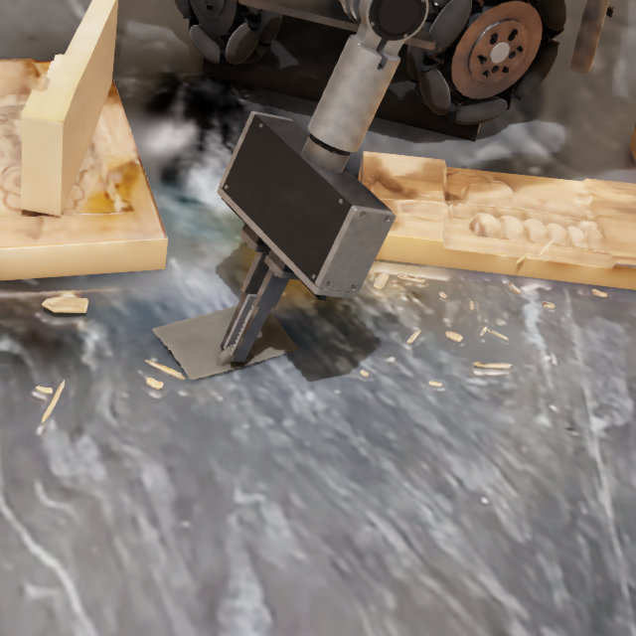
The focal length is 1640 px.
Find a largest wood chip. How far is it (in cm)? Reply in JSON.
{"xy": [53, 303], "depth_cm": 139.8}
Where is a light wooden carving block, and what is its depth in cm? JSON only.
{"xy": [71, 113], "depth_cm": 141.4}
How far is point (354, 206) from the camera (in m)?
1.241
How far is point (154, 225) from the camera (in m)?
1.459
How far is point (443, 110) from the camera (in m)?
1.639
